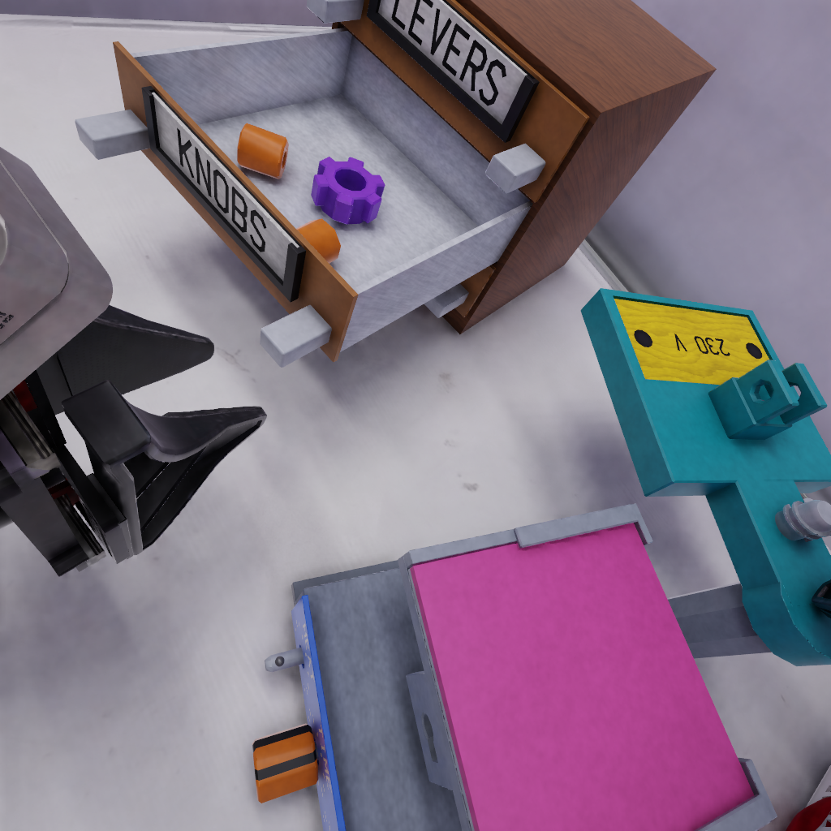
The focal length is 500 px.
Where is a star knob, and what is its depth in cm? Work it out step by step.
Position in the image: (361, 195)
Edges: (313, 178), (381, 201)
Size in pixels = sqrt((381 - 313)^2 + (201 - 178)^2) = 72 px
Physical size: about 4.6 cm
Distance from the camera = focal length * physical size / size in pixels = 500 * 4.6 / 72 = 31.9 cm
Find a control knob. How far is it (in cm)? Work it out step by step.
Position in the image: (259, 150)
Edges: (238, 142), (286, 159)
Size in pixels = sqrt((286 - 238)^2 + (159 - 142)^2) = 51 px
Physical size: about 3.3 cm
Distance from the camera = focal length * physical size / size in pixels = 500 * 3.3 / 51 = 32.4 cm
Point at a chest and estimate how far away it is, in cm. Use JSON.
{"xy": [461, 230], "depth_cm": 37.9}
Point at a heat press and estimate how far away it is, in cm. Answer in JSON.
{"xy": [682, 426], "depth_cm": 27.8}
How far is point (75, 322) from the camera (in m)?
0.098
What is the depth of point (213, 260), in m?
0.403
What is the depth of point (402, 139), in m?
0.394
